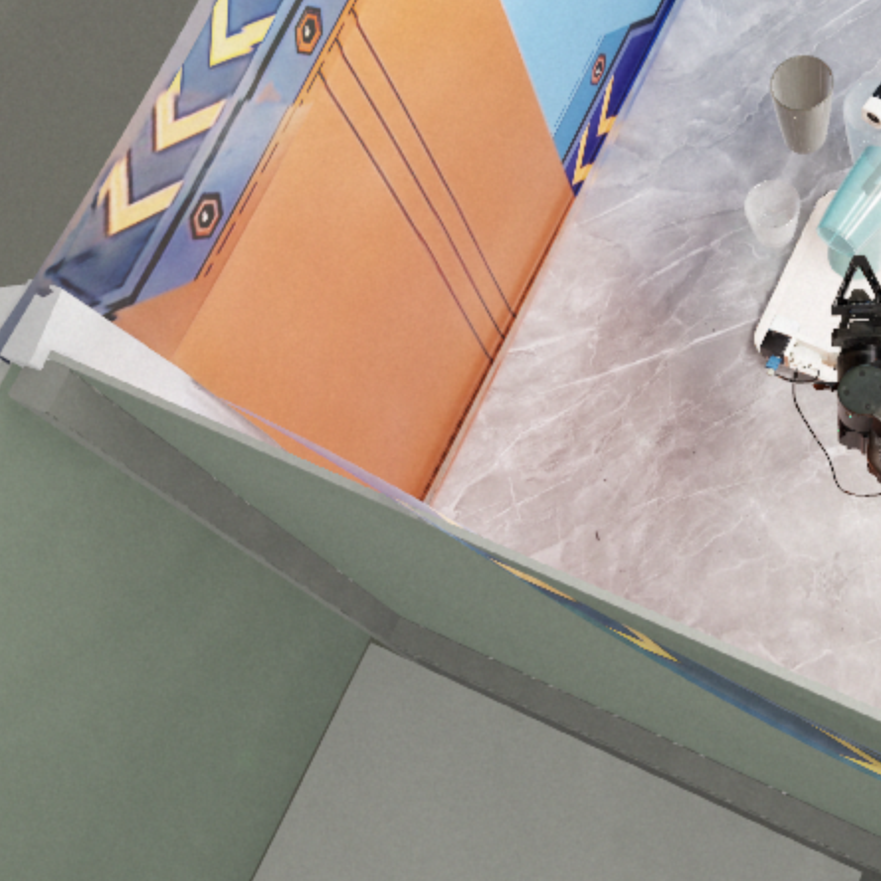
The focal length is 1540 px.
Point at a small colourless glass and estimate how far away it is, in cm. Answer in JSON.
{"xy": [777, 204], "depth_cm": 213.5}
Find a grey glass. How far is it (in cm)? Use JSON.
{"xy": [790, 84], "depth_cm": 211.3}
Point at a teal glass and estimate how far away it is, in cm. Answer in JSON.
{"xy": [858, 198], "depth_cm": 180.7}
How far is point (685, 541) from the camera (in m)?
2.055
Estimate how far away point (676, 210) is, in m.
2.189
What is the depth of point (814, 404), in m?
2.071
